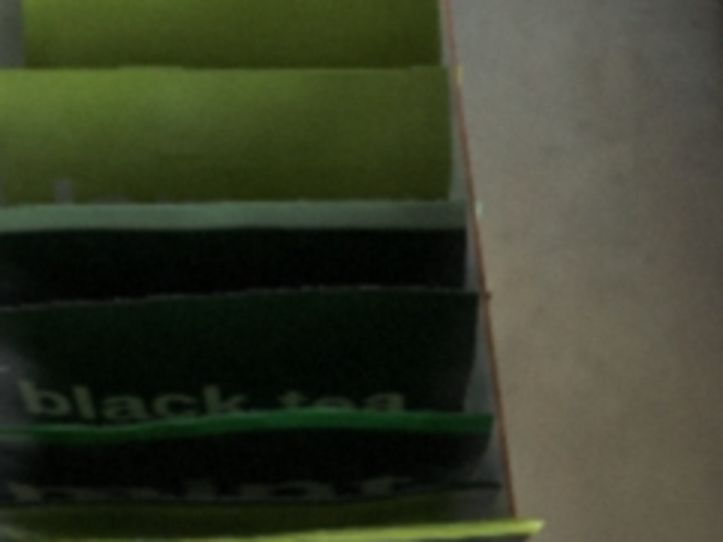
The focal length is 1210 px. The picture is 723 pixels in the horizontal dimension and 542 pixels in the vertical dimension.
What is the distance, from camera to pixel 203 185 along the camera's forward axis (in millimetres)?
163

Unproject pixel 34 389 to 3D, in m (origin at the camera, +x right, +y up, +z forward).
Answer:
(-0.040, -0.014, 0.146)

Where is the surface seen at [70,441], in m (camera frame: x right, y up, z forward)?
(-0.030, -0.018, 0.127)

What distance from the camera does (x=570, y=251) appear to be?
1.025ft

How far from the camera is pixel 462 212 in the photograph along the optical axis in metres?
0.142

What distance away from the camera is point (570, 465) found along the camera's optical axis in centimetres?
28.8

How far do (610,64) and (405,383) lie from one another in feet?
0.702

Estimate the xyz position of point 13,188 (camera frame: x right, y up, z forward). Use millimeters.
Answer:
(-48, 11, 164)

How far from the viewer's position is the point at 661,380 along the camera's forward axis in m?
0.298

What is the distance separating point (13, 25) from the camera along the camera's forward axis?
7.23 inches

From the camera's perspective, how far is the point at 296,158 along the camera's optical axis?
162 millimetres

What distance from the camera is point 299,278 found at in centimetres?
14.8

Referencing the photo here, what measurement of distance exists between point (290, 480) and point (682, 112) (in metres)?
0.223

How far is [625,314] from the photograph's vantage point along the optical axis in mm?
306
